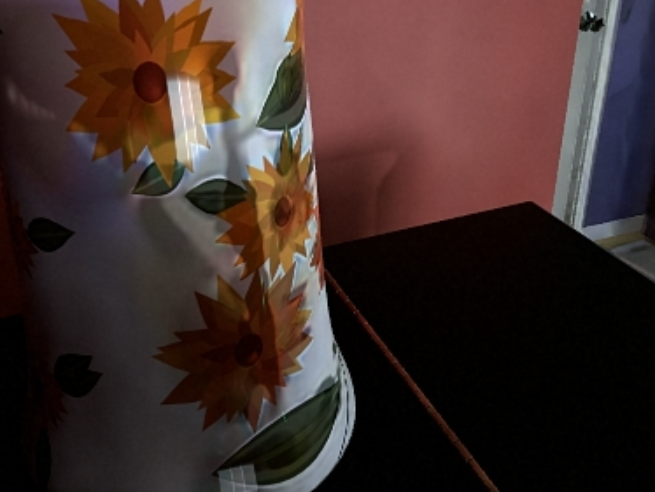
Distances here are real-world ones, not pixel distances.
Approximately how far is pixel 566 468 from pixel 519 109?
0.466m

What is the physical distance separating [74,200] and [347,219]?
0.489m

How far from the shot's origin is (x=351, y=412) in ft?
1.270

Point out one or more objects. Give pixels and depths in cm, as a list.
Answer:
- white floral cylinder vase [160,209]: 27.1 cm

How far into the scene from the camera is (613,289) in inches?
19.65

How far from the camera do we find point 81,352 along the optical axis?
304 millimetres

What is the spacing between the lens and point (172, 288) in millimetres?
287

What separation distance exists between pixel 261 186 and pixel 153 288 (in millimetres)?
56

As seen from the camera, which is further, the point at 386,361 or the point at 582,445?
the point at 386,361

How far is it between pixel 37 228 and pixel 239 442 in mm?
122

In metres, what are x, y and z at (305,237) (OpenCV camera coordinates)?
(-0.009, -0.004, 0.323)

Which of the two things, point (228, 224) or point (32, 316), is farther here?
point (32, 316)

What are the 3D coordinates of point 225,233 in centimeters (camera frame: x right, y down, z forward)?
(-3.8, -0.5, 28.5)

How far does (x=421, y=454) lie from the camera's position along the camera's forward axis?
0.380 metres

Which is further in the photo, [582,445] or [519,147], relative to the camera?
[519,147]

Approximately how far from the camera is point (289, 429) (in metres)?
0.342

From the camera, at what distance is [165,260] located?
281 millimetres

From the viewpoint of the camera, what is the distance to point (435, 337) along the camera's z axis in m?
0.458
